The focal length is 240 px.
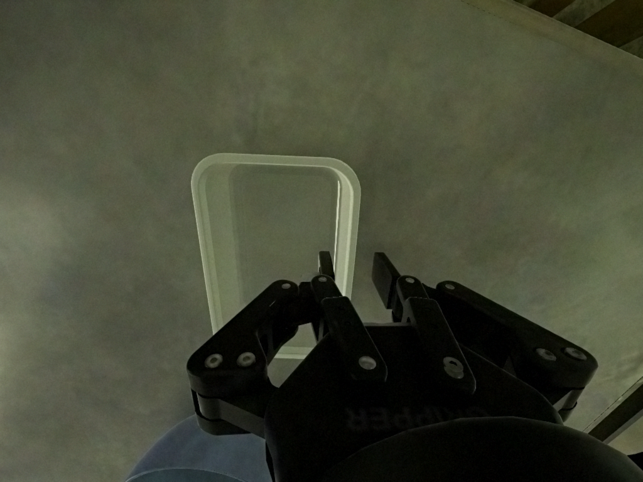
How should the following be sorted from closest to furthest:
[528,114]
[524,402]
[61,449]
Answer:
[524,402], [528,114], [61,449]

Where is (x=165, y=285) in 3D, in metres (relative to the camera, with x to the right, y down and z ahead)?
(-0.145, 0.041, 0.227)

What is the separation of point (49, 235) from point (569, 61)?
1.369 ft

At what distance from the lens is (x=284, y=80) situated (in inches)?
6.59

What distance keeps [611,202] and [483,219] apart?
0.10m

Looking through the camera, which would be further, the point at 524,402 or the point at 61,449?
the point at 61,449

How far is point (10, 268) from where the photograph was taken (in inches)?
8.68

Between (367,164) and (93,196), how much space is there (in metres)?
0.22

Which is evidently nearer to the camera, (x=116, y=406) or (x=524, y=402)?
(x=524, y=402)

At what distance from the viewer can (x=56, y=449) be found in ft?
1.04

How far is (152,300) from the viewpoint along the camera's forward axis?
23.3cm

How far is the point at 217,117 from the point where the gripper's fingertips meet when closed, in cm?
14.1

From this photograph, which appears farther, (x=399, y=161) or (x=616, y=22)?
(x=616, y=22)

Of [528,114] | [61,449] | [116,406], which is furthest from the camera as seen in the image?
[61,449]

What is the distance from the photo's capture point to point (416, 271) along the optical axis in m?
0.22

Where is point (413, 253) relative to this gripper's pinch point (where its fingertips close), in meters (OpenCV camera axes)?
(0.060, -0.005, 0.043)

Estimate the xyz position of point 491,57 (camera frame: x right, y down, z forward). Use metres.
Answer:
(0.113, -0.122, 0.163)

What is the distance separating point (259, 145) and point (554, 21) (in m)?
0.21

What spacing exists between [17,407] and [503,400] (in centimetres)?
48.7

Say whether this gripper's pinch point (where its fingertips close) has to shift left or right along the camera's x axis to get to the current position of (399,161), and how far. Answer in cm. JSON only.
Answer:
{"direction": "right", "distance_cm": 3.9}

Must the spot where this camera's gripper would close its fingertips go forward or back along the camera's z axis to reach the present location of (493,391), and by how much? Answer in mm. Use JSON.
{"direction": "back", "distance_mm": 101}

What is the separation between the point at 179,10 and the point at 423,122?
0.17m

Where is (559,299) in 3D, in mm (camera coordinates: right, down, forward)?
(227, 56, 232)

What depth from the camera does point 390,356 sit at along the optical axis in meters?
0.08

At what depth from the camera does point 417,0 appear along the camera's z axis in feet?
0.50

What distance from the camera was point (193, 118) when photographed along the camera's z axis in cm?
17.6

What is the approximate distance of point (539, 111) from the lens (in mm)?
174
